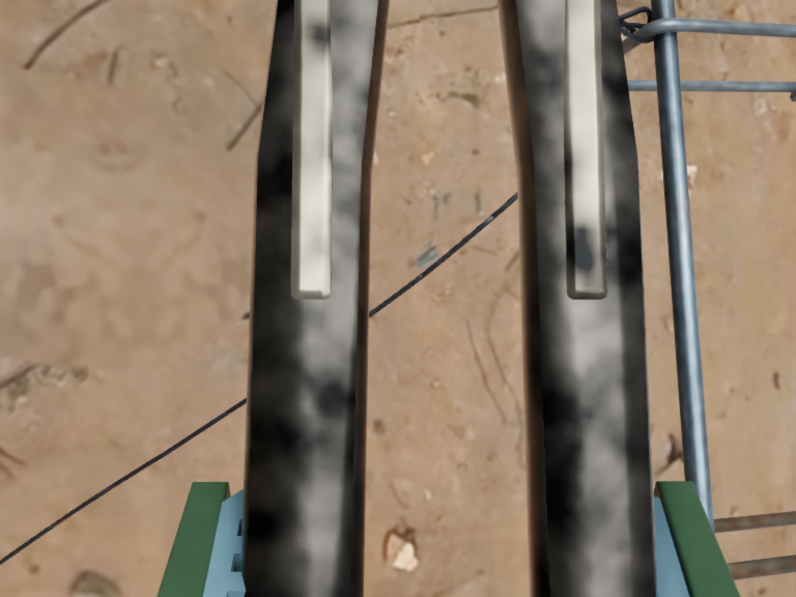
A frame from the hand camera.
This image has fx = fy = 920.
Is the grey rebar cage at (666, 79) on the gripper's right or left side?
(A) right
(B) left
A

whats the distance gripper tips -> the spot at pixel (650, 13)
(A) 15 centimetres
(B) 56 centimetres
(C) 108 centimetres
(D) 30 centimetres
D

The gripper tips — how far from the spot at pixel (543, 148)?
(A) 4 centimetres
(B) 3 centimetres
A

